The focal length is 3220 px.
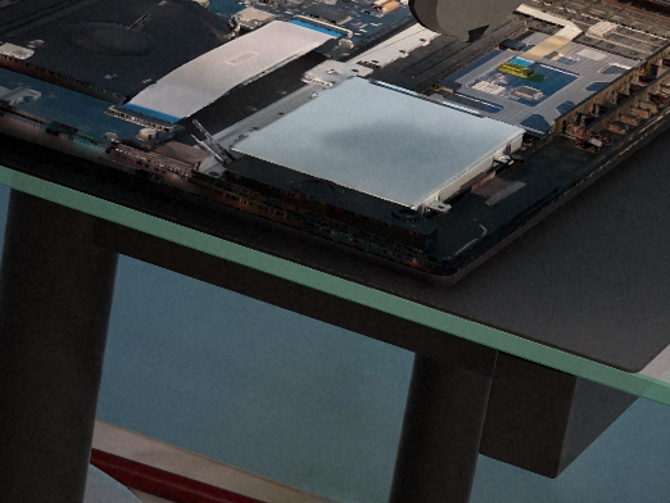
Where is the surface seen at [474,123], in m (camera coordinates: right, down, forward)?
(0.052, -0.048, 1.198)

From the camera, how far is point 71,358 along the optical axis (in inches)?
47.95

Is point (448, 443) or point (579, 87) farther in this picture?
point (448, 443)

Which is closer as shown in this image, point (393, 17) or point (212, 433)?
point (393, 17)

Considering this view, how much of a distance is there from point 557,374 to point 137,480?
1.481 metres

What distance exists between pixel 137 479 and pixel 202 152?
1.440 metres

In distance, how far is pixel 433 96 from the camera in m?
1.241

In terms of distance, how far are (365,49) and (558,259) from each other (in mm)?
183

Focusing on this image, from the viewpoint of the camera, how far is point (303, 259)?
43.05 inches

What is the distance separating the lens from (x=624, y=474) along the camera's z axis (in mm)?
2492

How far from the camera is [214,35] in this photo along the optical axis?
123.9 centimetres

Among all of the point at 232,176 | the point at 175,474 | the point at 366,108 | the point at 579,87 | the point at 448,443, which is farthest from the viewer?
the point at 175,474

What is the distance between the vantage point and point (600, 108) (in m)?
1.248

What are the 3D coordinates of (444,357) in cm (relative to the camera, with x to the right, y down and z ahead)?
(3.9, 3.8, 115.1)

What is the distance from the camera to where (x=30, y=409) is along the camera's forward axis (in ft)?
4.015

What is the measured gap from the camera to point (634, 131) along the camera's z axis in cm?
123.8

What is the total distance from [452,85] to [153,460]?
1403 mm
